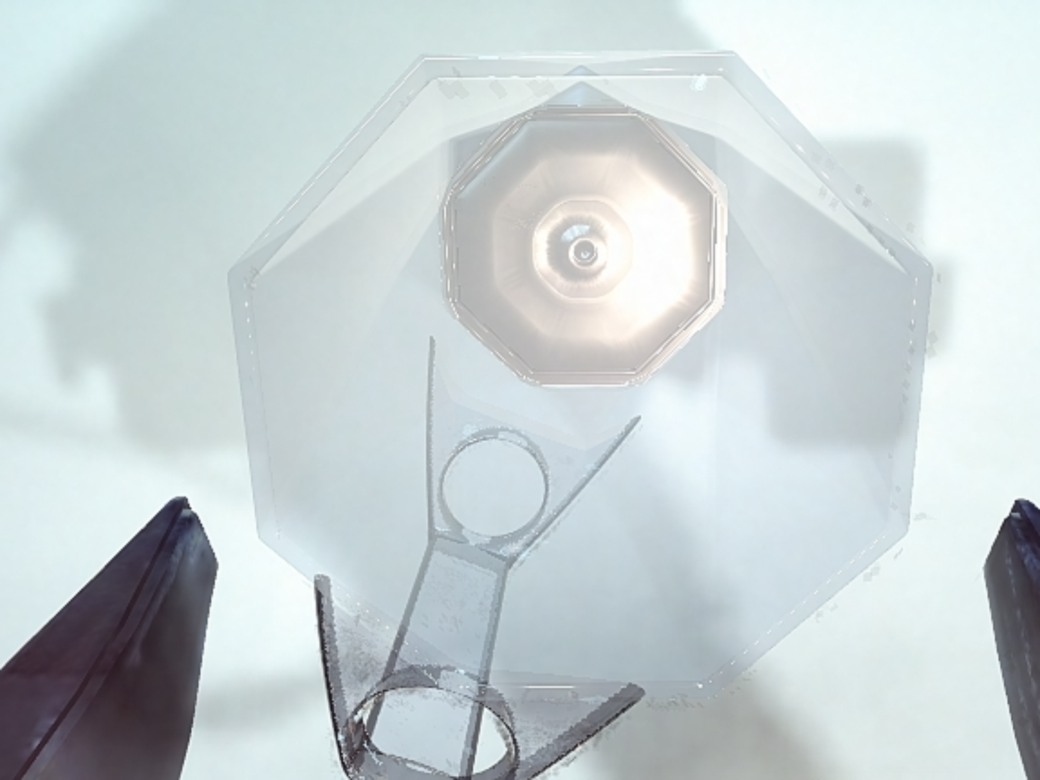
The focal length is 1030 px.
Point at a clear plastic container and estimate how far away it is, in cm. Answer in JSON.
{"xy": [501, 280], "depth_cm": 21.0}
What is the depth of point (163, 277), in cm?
21.6
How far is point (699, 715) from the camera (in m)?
0.249
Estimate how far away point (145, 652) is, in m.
0.096
